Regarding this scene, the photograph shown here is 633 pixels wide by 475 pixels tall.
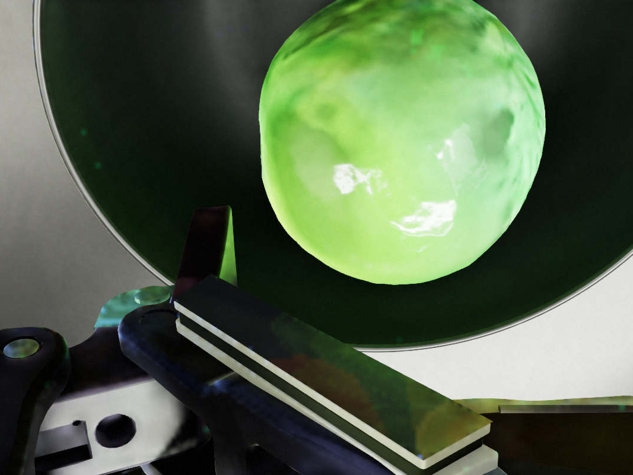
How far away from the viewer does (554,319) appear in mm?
323

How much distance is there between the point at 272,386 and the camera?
0.093m

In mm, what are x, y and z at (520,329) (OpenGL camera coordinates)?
(80, -36, -325)

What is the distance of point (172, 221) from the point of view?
0.788 feet

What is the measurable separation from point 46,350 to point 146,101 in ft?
0.468

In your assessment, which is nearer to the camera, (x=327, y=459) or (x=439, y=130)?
(x=327, y=459)

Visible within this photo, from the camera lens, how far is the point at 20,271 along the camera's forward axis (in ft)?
1.006

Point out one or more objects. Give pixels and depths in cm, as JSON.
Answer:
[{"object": "green ball", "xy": [391, 128], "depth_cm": 19.4}]

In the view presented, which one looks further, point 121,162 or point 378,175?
point 121,162

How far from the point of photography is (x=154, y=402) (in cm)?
11.6

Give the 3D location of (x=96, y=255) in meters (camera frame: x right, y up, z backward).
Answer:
(-0.082, -0.007, -0.305)

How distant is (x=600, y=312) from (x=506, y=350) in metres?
0.039

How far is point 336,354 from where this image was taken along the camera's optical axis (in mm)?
93

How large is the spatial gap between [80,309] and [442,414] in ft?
0.833

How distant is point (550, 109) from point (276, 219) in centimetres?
9.2

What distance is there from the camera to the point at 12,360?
108mm

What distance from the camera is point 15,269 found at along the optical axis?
0.306 m
